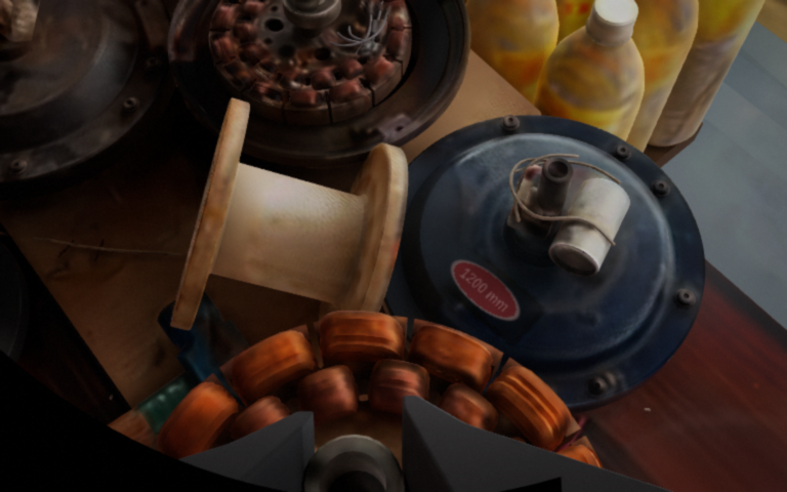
[request] Should the TCP slide left or right to align with the cream plastic spool at column 304, row 239?
[A] left
[B] right
[reply] A
[request] Determine whether the gripper is lined up with the beige wire at column 534, row 161 to a tolerance of 50 millimetres.
[A] No
[B] Yes
[reply] A
[request] How far must you still advance to be level with the beige wire at column 534, row 161?
[A] 298 millimetres
[B] 164 millimetres
[reply] A
[request] The cream plastic spool at column 304, row 239: still ahead of the fingertips after they advance 100 millimetres in the direction they face?
[A] Yes
[B] No
[reply] A
